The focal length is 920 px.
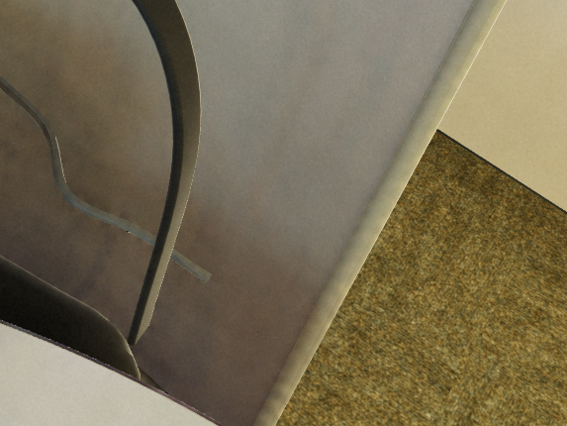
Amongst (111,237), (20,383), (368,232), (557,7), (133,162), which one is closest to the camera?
(20,383)

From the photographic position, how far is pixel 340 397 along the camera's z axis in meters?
1.316

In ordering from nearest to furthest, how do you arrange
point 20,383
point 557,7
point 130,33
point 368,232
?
point 20,383 → point 368,232 → point 130,33 → point 557,7

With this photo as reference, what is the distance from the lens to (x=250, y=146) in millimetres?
581

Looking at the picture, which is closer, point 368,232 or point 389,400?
point 368,232

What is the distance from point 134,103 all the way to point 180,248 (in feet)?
0.363

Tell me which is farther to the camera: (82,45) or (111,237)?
(111,237)

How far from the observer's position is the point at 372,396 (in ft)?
4.365

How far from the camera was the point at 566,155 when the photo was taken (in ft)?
5.176

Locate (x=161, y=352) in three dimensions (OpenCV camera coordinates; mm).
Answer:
(-94, 108, 720)

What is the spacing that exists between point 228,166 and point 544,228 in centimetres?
114.0

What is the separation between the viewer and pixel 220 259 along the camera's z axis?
2.097 feet

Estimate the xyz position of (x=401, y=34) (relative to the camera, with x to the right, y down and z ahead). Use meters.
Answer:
(0.063, -0.095, 0.482)

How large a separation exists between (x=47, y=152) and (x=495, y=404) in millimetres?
917

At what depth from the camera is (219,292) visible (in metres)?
0.653

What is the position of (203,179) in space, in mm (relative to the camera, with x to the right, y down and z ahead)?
(-54, -22, 617)

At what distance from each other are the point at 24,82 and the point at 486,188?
114.5cm

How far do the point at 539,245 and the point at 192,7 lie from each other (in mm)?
1168

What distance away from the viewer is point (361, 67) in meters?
0.507

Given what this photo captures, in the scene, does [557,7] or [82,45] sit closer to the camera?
[82,45]

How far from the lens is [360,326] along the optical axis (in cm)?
139.8

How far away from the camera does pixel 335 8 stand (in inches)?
19.81

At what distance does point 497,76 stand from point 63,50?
42.62 inches
